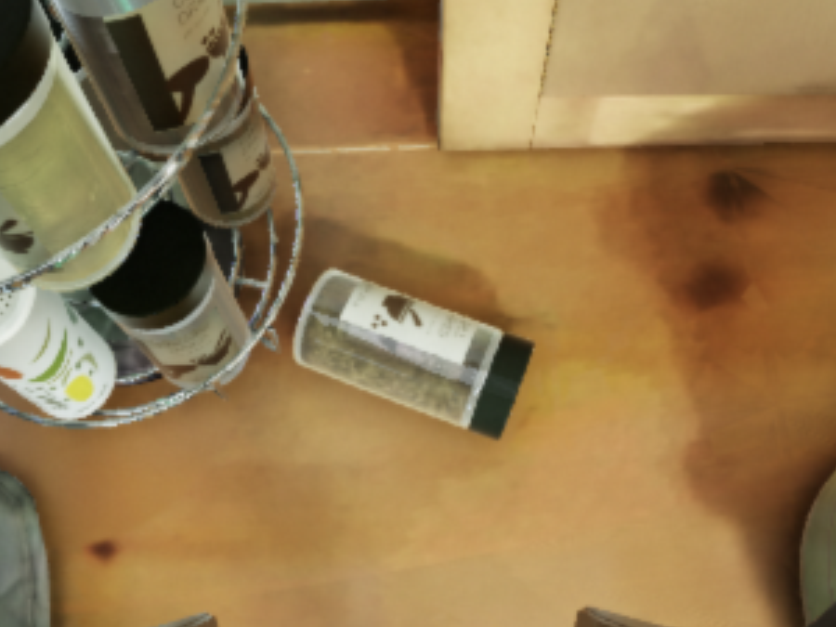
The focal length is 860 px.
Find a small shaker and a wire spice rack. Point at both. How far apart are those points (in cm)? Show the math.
Small shaker: at (447, 380), depth ≈ 32.6 cm
Wire spice rack: at (229, 241), depth ≈ 39.1 cm
Gap in the image plane ≈ 10.9 cm
Depth gap = 39.1 - 32.6 = 6.5 cm
Distance = √(gap in the image plane² + depth gap²) = √(10.9² + 6.5²) = 12.7 cm
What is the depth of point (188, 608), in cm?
31.8
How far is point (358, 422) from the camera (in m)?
0.358
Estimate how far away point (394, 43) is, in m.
0.457
